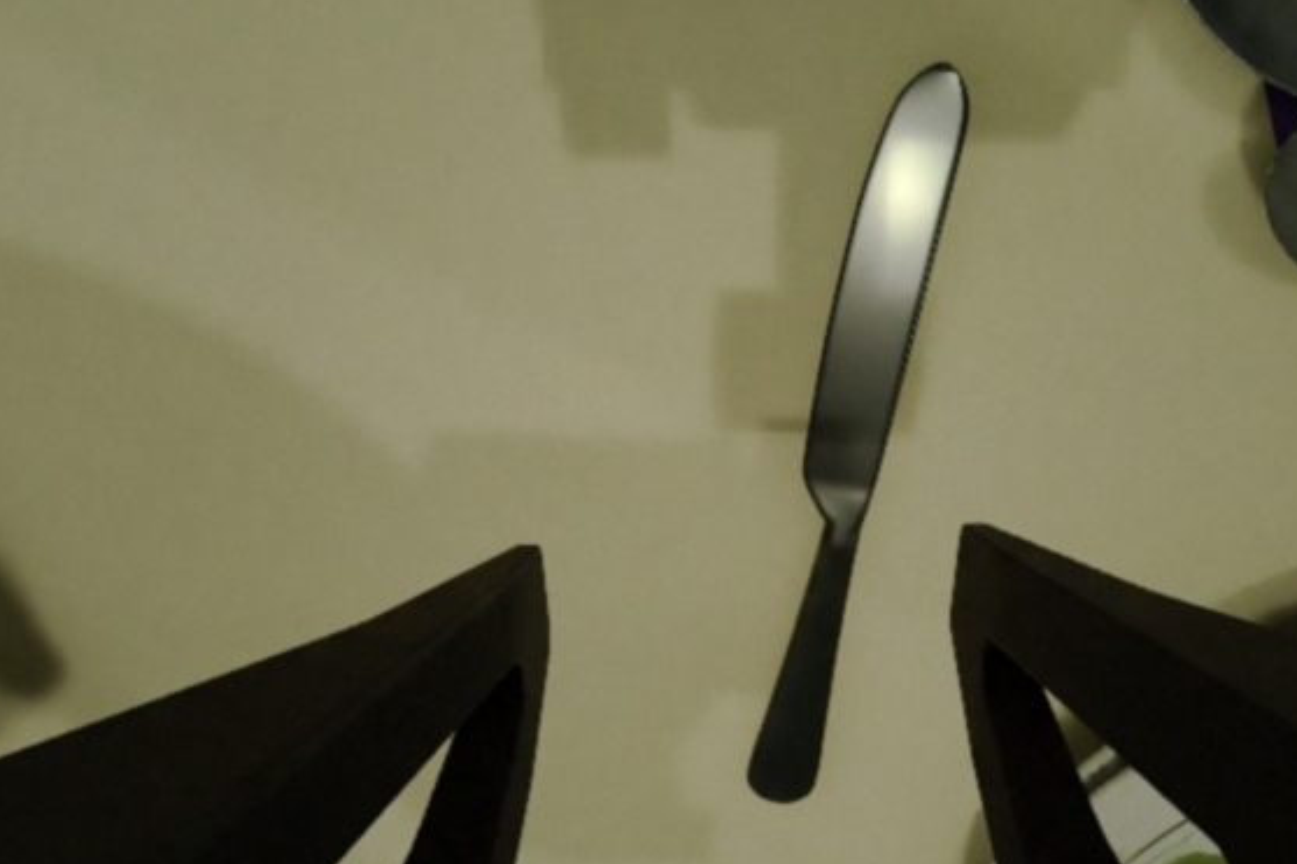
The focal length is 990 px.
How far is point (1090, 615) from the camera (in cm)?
7.4
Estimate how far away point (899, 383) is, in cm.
22.8
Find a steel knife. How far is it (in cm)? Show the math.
Location: (841, 455)
Opposite edges: (810, 421), (889, 439)
Apparent span = √((889 - 810)² + (439 - 421)²) = 81 px
True span ≈ 1.9 cm
Depth = focal length × true span / apparent span = 990 × 1.9 / 81 = 23.2 cm
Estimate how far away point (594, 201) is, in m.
0.209
